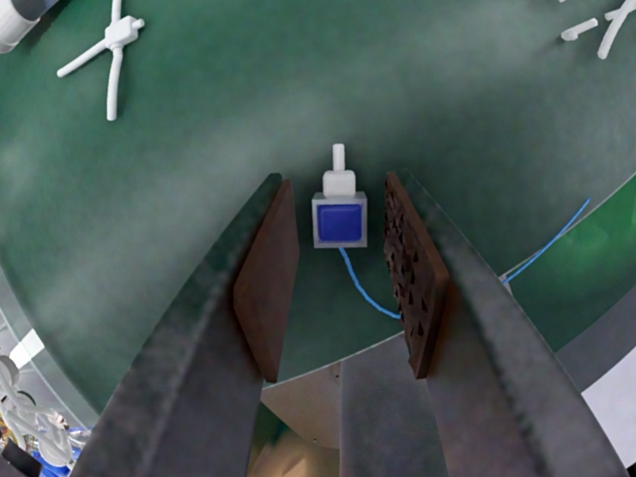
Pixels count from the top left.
In the gripper's frame, the white tube connector @ column 116, row 39's up/down displacement from the approach line is 62 mm up.
Moving straight along its axis, the tool tip reaches the level of the white tube connector @ column 116, row 39 after 18 mm.
From the current fingertip position, the spot at column 376, row 395 is reached by moving 49 mm to the right, 354 mm down and 151 mm forward.
Among the spot at column 366, row 400 and the spot at column 621, row 15, the end effector's fingertips are closer to the spot at column 621, row 15.
The horizontal offset in the image from the tool tip to the white tube connector @ column 116, row 39 is 81 mm to the left.
